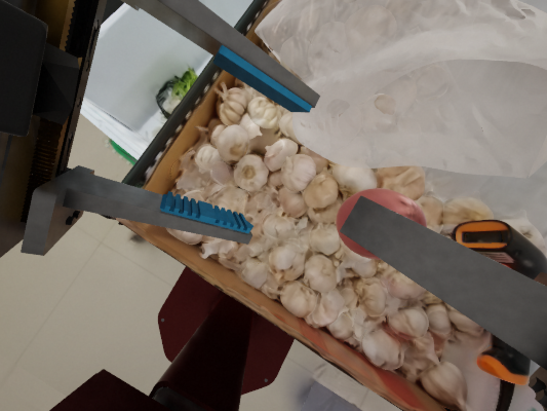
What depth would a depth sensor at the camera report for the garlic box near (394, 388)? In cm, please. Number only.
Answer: 25.5
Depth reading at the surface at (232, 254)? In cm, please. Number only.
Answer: 34.5
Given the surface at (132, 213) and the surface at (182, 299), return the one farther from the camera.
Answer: surface at (182, 299)
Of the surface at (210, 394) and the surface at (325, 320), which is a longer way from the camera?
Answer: surface at (210, 394)
